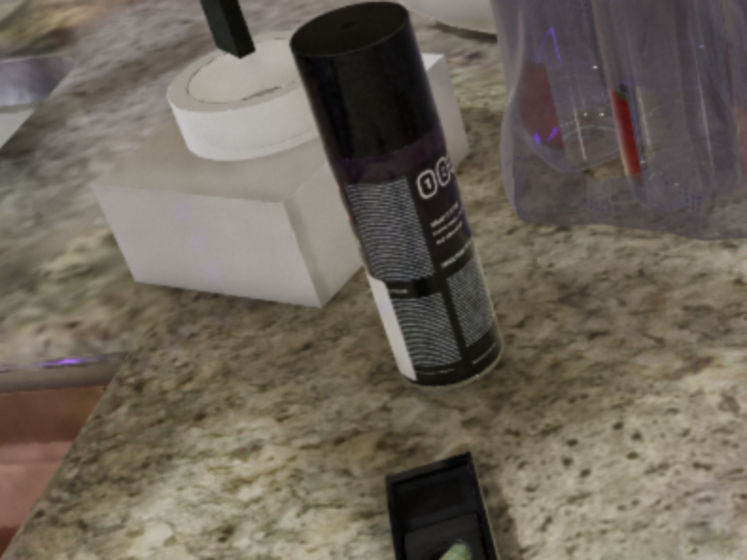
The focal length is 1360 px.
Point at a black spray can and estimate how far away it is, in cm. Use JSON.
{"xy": [424, 262], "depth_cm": 59.9}
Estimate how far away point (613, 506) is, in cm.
55.5
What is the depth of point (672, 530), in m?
0.537
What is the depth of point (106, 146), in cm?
94.4
